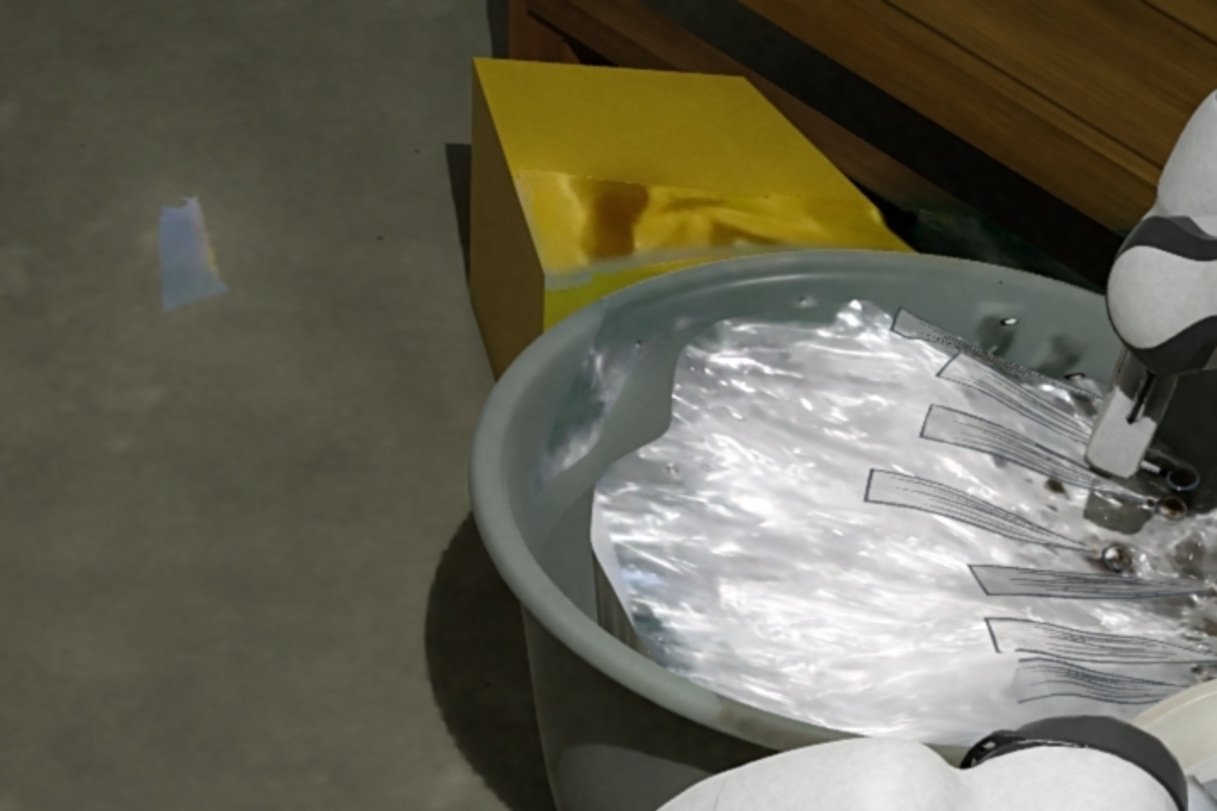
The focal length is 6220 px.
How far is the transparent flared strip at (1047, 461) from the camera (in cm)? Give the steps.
Actual size ≈ 18.6 cm
Opposite edges: (925, 418), (1187, 510)
Apparent size = √((1187 - 925)² + (510 - 418)²) = 278 px
Distance = focal length · actual size / apparent size = 6220 · 18.6 / 278 = 416.2 cm
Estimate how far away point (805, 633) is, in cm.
399.5
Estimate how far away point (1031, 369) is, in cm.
430.5
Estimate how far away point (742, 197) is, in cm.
441.7
